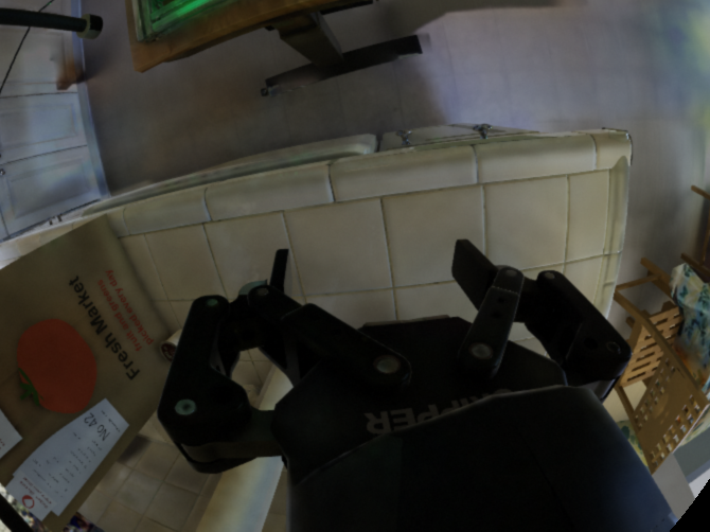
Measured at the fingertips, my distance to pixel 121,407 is 422mm.
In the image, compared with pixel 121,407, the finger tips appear higher.
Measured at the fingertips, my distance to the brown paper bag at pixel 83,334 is 406mm.
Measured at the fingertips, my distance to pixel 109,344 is 407mm.
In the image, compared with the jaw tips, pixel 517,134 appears higher.
